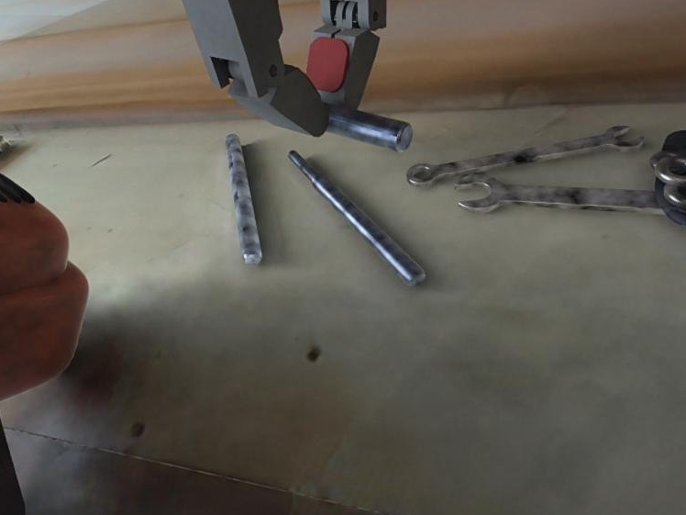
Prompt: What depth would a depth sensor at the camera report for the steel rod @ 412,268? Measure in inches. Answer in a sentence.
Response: It's 9 inches away.

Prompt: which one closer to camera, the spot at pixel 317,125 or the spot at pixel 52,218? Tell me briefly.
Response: Going with the spot at pixel 52,218.

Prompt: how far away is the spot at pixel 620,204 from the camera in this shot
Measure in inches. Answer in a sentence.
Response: It's about 10 inches away.

